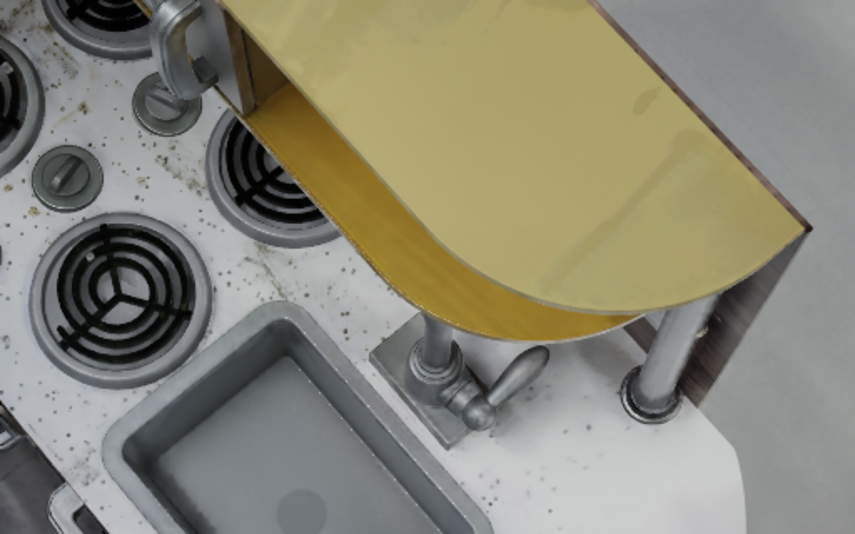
<question>Does the hob knob at <70, 182> measure less than 0.02 m from side to side?
A) No B) Yes</question>
<answer>A</answer>
<question>Where along the depth axis is the hob knob at <70, 182>, counting from the camera?
A) 3.27 m B) 1.50 m</question>
<answer>B</answer>
<question>The tap lever — depth?
A) 2.30 m B) 1.41 m</question>
<answer>B</answer>
